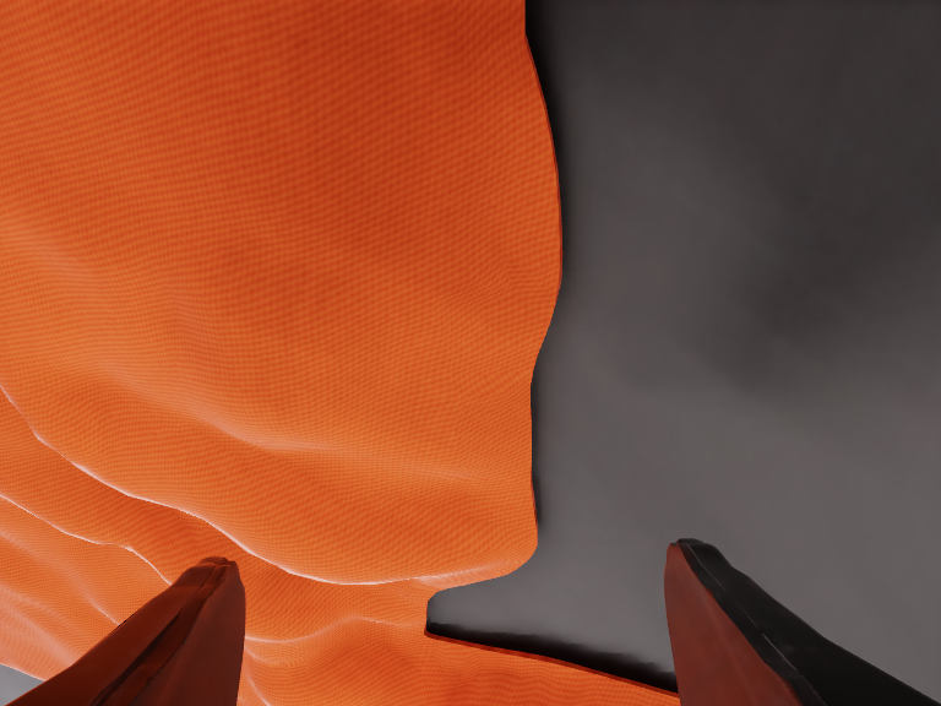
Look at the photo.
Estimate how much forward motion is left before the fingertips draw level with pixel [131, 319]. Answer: approximately 4.8 cm
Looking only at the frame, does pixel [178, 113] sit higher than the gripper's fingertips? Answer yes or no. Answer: yes
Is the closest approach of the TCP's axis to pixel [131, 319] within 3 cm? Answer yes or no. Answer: no
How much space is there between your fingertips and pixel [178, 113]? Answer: approximately 6.6 cm
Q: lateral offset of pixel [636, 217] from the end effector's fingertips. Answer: right: 2.6 cm
